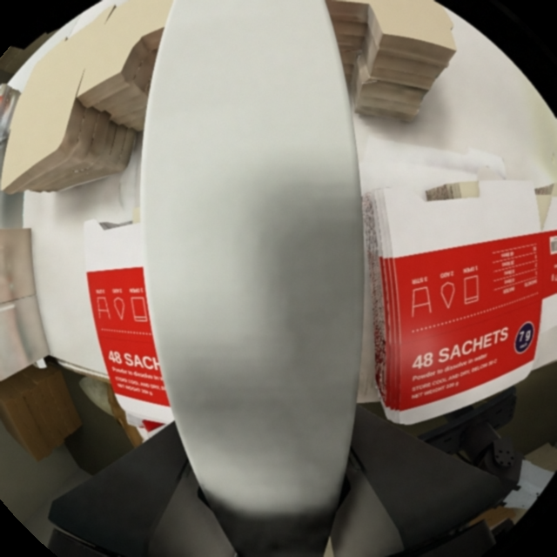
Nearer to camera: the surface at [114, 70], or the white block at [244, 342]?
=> the white block at [244, 342]
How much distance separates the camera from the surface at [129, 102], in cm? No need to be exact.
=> ~20 cm
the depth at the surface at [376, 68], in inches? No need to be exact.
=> ~6 in
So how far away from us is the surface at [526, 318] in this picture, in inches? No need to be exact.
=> ~7 in
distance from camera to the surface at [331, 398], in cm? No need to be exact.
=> ~3 cm
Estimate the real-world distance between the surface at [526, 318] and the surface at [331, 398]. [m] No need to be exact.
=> ~0.34 m
